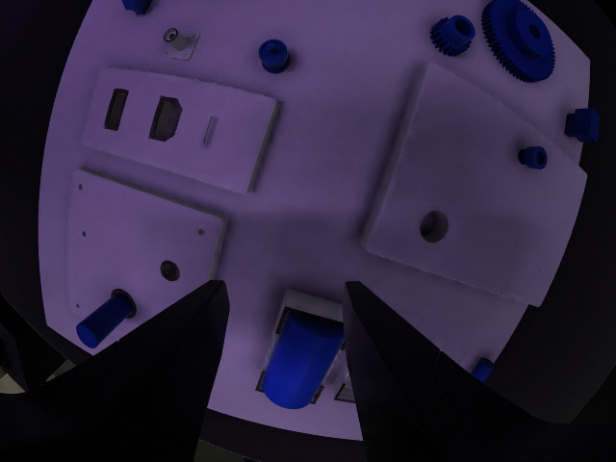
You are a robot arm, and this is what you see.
Query: Please verify whether the lens is less than 20 cm from the small blue fastener @ x=533, y=156.
Result: Yes
Query: Tell me the distance between the small blue fastener @ x=533, y=156 and the short blue cylinder @ x=102, y=324.
Result: 25.0 cm
Query: From this vantage point, how far off is the small blue gear @ x=456, y=32?
Result: 10.2 cm
Query: Between the small blue block @ x=584, y=119 and the large blue gear @ x=534, y=51, what's the distance?
Result: 6.1 cm
